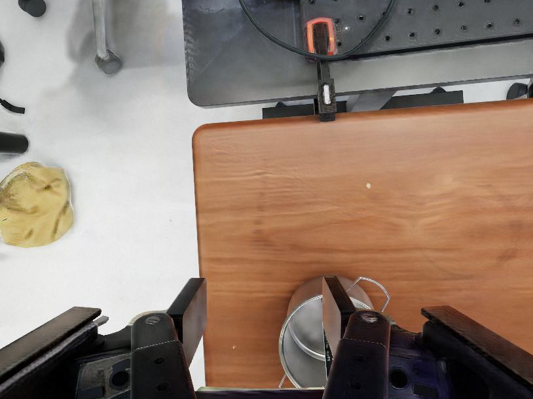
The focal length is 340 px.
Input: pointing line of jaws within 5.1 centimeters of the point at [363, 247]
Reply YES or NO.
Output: NO
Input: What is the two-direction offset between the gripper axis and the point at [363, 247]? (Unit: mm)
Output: Go 100 millimeters right and 35 millimeters down.
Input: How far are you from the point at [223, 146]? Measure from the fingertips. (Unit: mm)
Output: About 244 millimeters straight-line.
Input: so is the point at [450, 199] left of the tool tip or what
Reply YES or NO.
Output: NO
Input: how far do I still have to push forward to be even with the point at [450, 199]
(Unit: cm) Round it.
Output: Approx. 19 centimeters.
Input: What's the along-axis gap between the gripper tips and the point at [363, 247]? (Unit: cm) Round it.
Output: 20 centimeters from the fingertips.
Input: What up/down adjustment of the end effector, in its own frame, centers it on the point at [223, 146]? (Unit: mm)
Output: You'd move 71 millimeters up.
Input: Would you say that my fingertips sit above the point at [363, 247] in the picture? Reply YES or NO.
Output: NO.
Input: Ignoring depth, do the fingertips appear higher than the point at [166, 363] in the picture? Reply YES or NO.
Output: YES.
